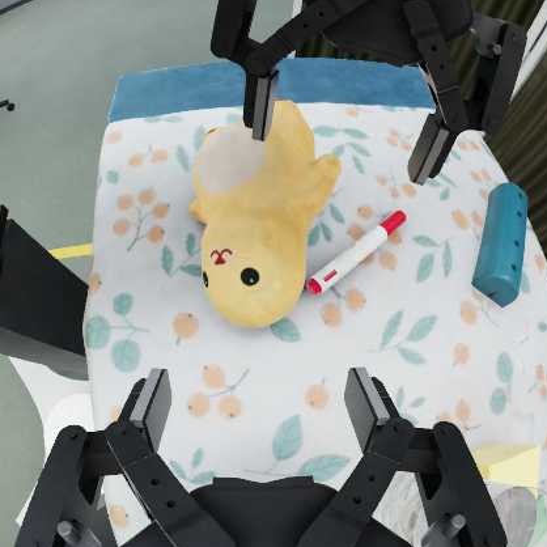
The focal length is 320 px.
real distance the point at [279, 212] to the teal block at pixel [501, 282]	25.5 cm
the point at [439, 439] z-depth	9.3 cm
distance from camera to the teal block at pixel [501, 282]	28.1 cm
